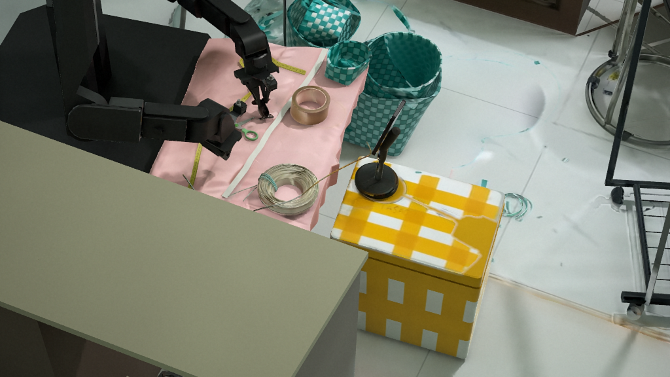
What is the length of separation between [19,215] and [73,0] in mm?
570

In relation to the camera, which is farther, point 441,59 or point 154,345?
point 441,59

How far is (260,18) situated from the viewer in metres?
4.17

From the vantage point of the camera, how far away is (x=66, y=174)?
111.65 inches

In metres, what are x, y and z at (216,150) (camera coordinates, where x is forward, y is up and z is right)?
(3.332, 0.093, -0.289)

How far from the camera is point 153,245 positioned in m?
2.71

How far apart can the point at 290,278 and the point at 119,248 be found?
347 millimetres

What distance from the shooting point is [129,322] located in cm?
259.2

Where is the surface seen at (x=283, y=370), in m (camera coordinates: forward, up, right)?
(2.527, -0.335, -0.095)

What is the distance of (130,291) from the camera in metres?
2.64

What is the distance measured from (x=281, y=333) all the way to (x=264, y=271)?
0.494ft

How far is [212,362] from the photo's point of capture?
2.54 metres

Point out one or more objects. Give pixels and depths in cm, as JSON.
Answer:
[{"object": "small green woven basket", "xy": [345, 55], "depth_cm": 372.1}, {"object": "black stand", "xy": [377, 175], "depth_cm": 333.5}, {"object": "white strip", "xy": [255, 154], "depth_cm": 348.1}]

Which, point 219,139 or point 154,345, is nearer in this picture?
point 154,345

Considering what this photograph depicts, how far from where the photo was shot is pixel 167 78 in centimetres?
374.4

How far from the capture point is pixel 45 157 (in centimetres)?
286.6

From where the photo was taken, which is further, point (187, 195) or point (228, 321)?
point (187, 195)

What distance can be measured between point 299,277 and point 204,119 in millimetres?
665
